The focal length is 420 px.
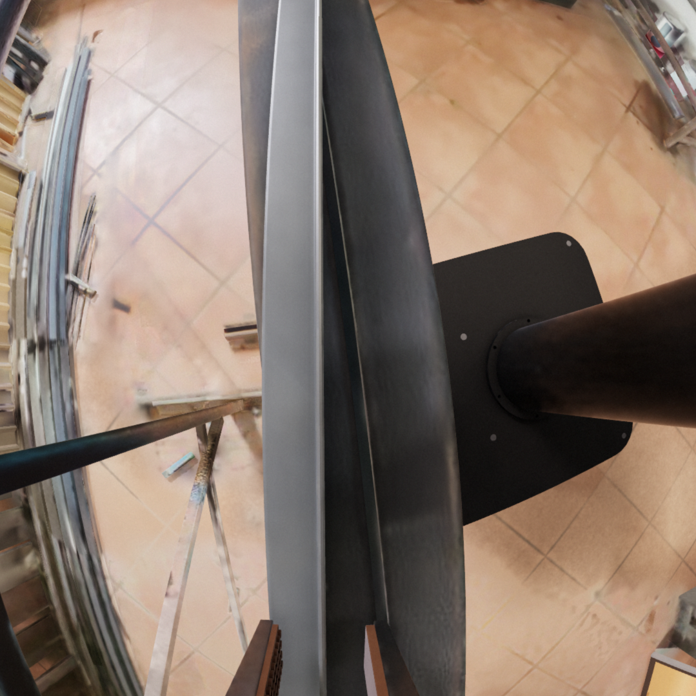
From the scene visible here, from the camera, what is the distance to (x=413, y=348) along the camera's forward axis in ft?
0.489

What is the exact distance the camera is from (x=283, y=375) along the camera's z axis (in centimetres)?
14.4

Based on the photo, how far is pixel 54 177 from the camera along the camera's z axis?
1085 millimetres

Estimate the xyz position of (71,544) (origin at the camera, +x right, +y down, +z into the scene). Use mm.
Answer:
(-837, 602, 990)

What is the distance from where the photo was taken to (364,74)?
0.158 metres

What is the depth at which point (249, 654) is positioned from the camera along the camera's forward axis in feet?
0.332

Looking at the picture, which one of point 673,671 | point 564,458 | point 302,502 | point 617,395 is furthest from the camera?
point 673,671

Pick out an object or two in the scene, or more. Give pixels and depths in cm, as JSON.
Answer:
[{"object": "steel bars", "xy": [52, 433], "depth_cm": 101.8}, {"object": "grey steel bar", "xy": [295, 29], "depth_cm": 15.8}]

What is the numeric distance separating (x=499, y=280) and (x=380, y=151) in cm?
67.3

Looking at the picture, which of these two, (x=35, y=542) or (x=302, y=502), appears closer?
(x=302, y=502)

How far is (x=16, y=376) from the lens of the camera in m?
1.040

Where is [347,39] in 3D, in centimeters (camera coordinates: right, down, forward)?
(0.2, -14.4, 16.0)

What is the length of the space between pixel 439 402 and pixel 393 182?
8.5 centimetres

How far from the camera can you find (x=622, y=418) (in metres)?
0.435

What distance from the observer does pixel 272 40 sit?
0.160m

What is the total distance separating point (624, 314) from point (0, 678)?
611mm
